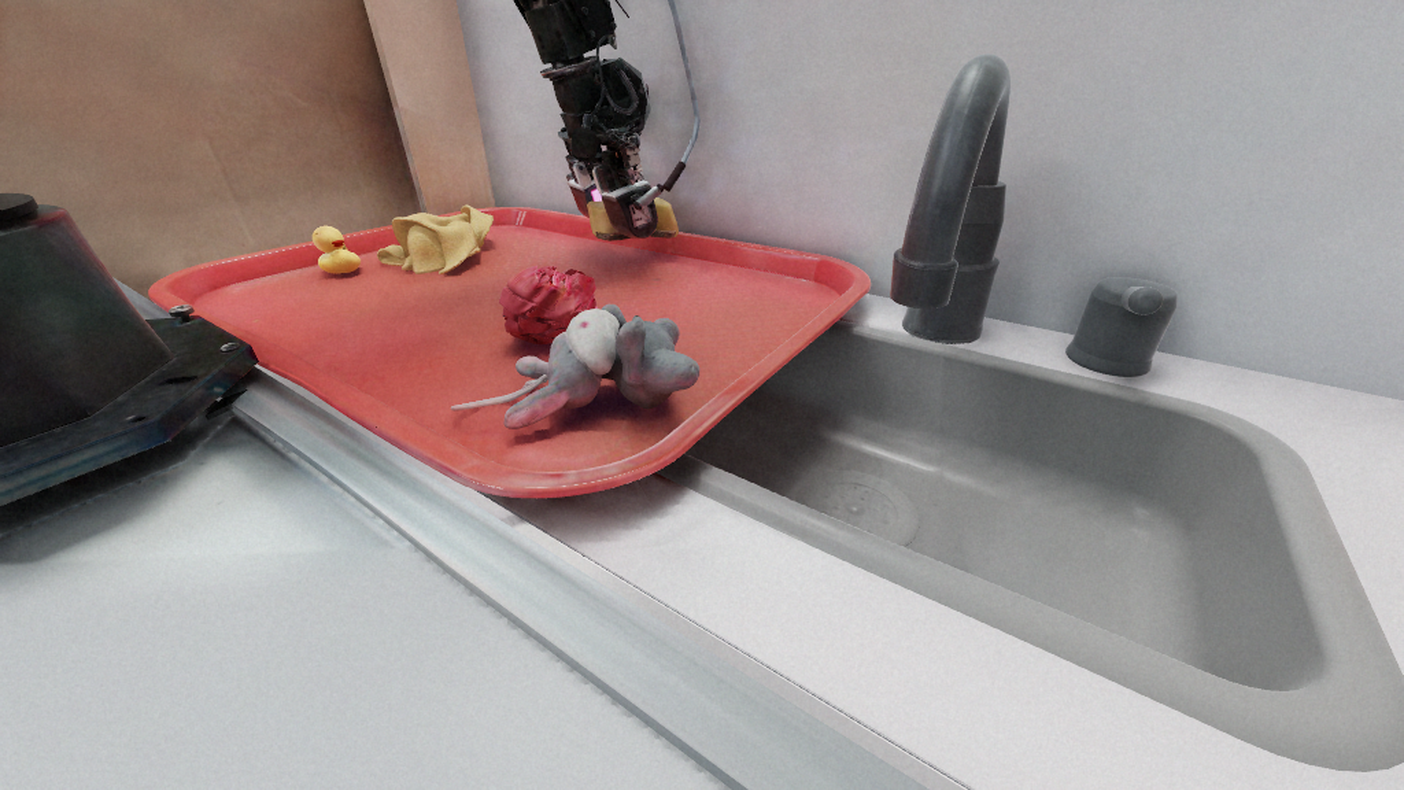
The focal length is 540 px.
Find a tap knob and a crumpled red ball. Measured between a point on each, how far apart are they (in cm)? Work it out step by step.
Tap knob: pixel (1111, 327), depth ≈ 26.8 cm
Crumpled red ball: pixel (536, 307), depth ≈ 27.4 cm
Offset across the image ≈ 29.0 cm
Depth offset = 27.4 − 26.8 = 0.6 cm
Total distance = √(offset across the image² + depth offset²) = √(29.0² + 0.6²) = 29.0 cm
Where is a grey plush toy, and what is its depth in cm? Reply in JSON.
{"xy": [595, 333], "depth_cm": 21.4}
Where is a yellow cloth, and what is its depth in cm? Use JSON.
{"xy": [450, 235], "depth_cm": 40.9}
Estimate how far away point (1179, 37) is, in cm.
24.9
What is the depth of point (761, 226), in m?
0.413
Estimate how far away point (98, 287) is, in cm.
19.9
